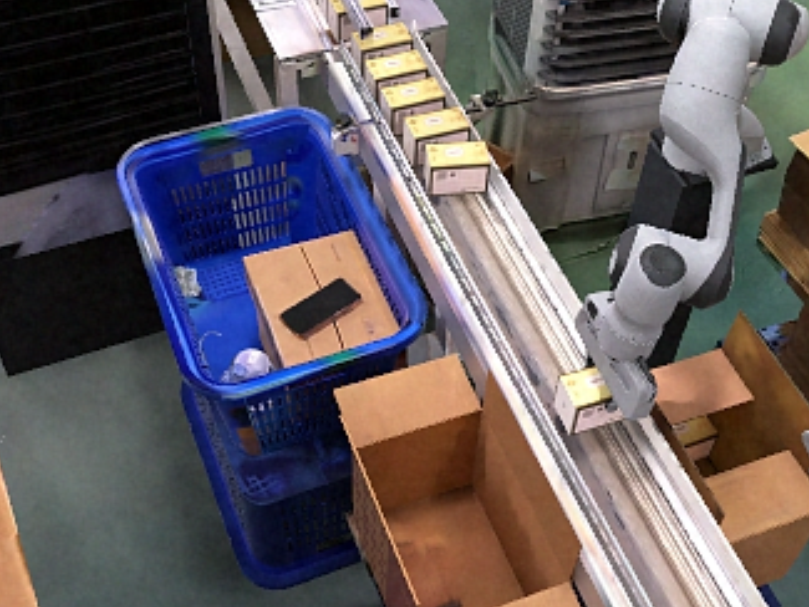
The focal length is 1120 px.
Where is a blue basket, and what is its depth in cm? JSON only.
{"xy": [314, 202], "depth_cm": 265.3}
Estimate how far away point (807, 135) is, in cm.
234.9
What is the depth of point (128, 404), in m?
2.894
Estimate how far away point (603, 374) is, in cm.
174.4
